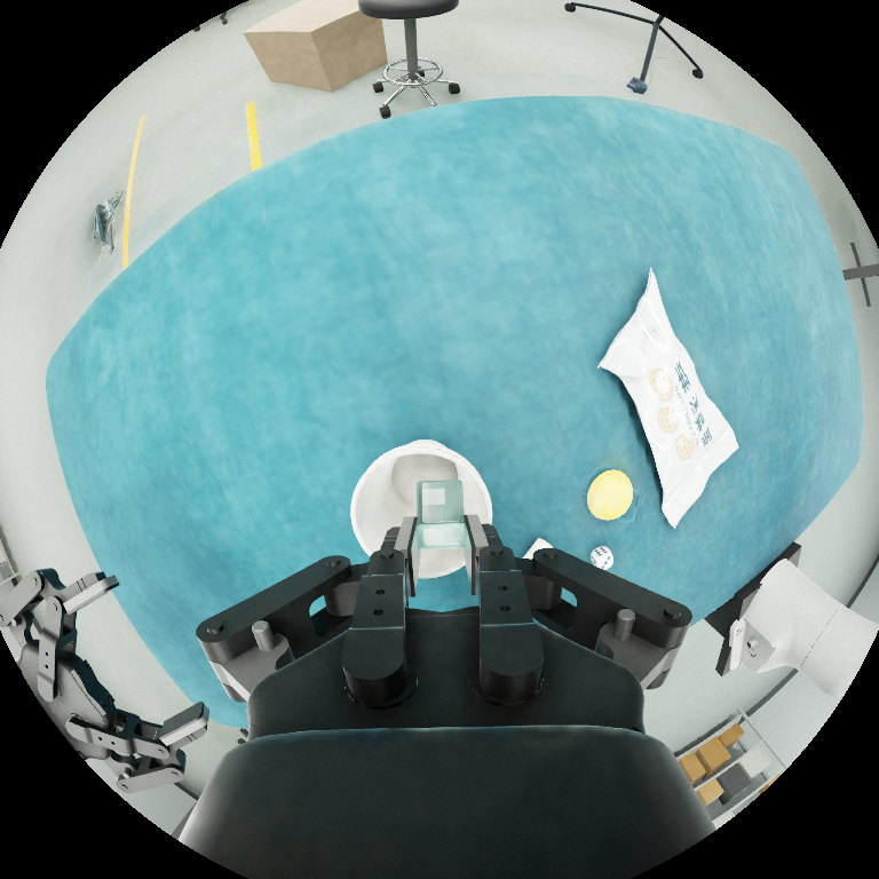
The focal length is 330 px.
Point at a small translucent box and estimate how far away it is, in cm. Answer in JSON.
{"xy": [437, 525], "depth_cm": 14.5}
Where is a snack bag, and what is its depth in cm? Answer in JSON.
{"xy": [681, 466], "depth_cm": 24.8}
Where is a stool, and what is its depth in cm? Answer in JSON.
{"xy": [413, 76], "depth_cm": 65.4}
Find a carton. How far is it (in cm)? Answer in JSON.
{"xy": [329, 81], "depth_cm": 69.5}
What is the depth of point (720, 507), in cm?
28.2
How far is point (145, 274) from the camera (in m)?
0.229
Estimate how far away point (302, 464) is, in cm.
26.5
